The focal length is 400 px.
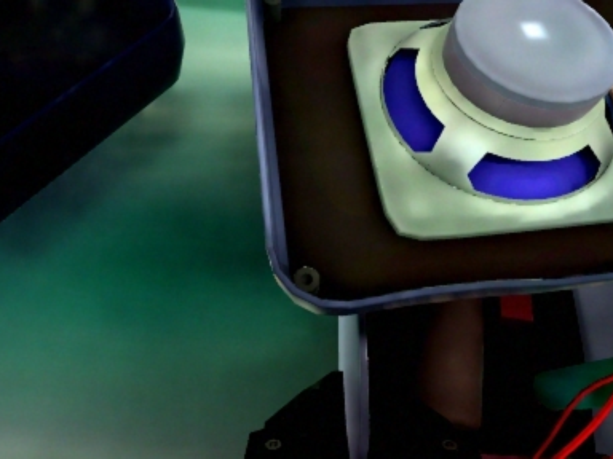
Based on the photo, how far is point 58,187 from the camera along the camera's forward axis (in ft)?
0.920

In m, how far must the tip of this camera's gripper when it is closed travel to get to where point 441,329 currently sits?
0.055

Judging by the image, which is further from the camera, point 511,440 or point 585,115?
point 511,440

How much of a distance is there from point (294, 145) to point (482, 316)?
12.9cm

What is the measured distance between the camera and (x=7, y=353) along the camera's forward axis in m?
0.235

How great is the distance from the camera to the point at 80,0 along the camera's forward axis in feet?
0.697

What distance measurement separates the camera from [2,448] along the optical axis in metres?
0.216

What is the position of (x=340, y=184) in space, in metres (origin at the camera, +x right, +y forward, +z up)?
(0.012, 0.139, 0.016)

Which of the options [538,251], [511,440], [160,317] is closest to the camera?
[538,251]

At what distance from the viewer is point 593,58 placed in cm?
11.7

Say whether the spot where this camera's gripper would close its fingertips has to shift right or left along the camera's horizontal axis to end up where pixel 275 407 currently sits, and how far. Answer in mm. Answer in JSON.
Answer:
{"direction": "left", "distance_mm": 35}

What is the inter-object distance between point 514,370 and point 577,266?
0.329 ft

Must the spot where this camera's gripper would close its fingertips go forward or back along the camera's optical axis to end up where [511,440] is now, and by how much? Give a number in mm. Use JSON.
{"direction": "forward", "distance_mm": 29}

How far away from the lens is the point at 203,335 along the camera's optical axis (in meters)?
0.241

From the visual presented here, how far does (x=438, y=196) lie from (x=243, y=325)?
0.510 ft

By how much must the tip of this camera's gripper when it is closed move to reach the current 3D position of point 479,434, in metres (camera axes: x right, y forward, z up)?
(0.066, 0.030, -0.029)

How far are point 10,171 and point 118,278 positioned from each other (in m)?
0.112

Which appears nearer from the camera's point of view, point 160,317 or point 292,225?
point 292,225

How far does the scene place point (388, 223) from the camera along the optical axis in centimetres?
13.3

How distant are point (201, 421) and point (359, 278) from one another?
0.151m

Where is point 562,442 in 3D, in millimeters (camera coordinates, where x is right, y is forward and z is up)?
(125, 192, -104)

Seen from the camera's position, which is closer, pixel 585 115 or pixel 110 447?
pixel 585 115

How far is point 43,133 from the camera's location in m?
0.158

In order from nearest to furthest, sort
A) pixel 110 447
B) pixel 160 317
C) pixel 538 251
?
pixel 538 251
pixel 110 447
pixel 160 317

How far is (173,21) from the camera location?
176 mm

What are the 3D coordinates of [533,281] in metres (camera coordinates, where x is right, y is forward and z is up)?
(0.062, 0.108, -0.014)

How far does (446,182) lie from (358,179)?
0.029 metres
